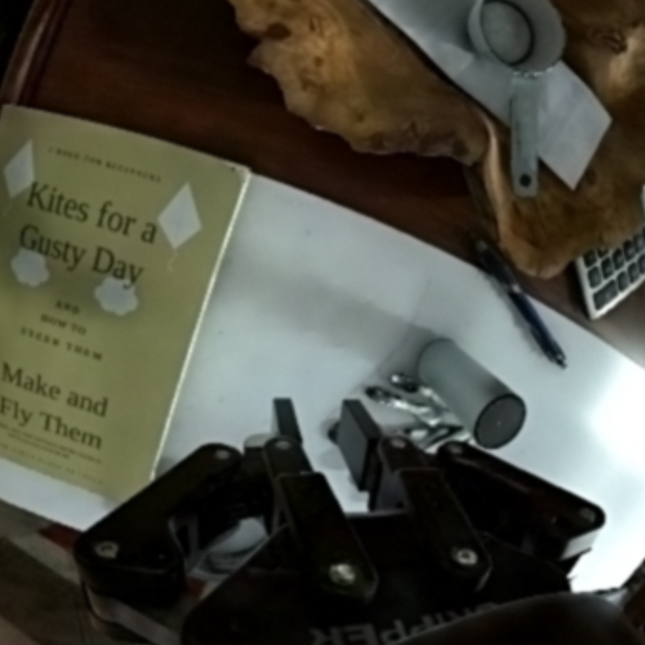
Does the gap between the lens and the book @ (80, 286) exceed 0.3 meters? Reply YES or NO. NO
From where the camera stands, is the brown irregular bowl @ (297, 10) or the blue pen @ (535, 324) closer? The brown irregular bowl
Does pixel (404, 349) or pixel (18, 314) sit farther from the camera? Pixel (404, 349)
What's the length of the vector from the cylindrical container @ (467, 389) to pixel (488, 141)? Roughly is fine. 0.12 meters
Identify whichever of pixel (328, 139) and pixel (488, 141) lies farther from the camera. Pixel (328, 139)
